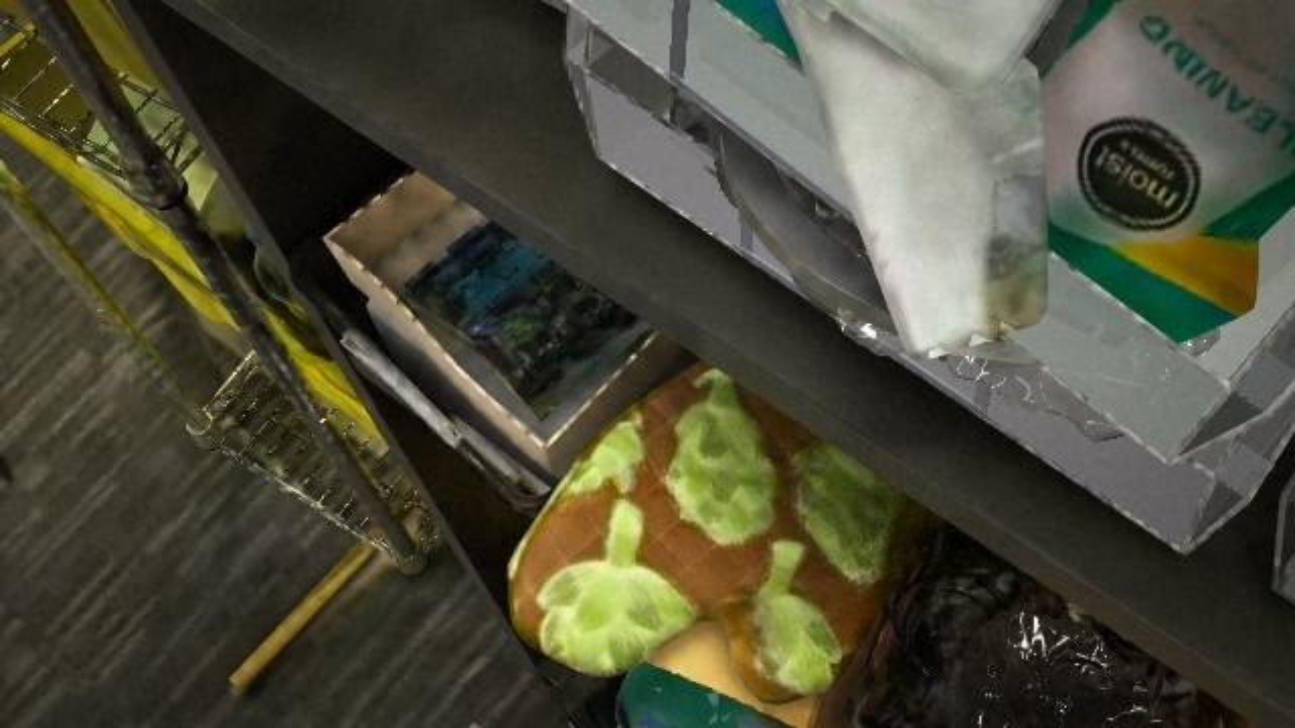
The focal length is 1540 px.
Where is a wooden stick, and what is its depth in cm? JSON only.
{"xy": [312, 605], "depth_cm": 173.6}
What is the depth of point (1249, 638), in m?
0.481
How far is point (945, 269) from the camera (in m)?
0.370
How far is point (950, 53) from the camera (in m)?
0.362
